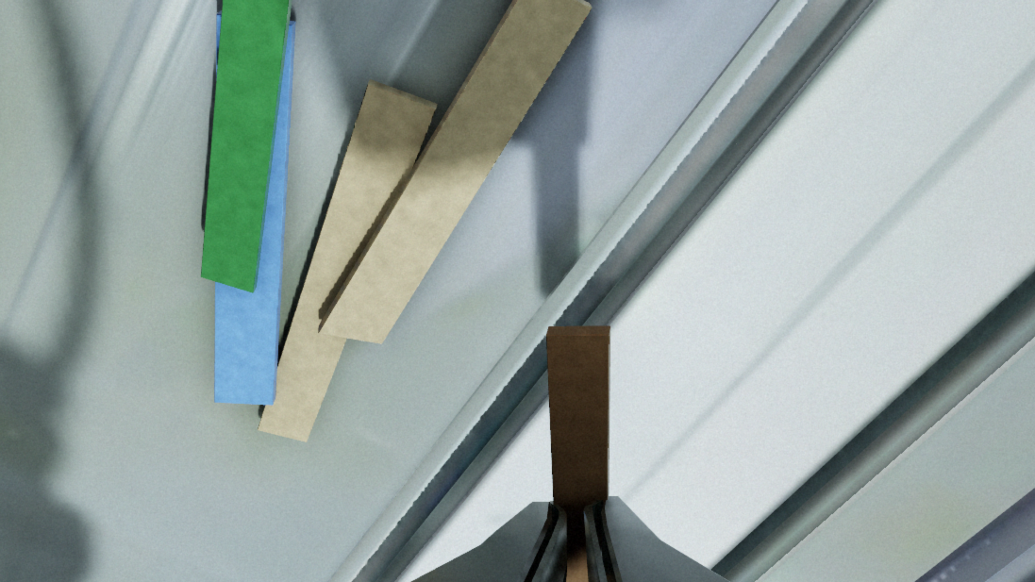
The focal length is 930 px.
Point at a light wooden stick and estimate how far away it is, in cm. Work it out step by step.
Position in the image: (394, 241)
Edge pixels: (424, 149), (481, 184)
Apparent span = sqrt((481 - 424)^2 + (184 - 149)^2) = 67 px
True span ≈ 1.3 cm
Depth = focal length * true span / apparent span = 930 * 1.3 / 67 = 18.0 cm
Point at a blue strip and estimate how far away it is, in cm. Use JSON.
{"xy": [250, 317], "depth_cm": 19.8}
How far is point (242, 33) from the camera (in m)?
0.16
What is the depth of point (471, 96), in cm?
17.2
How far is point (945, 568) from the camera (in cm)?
37.2
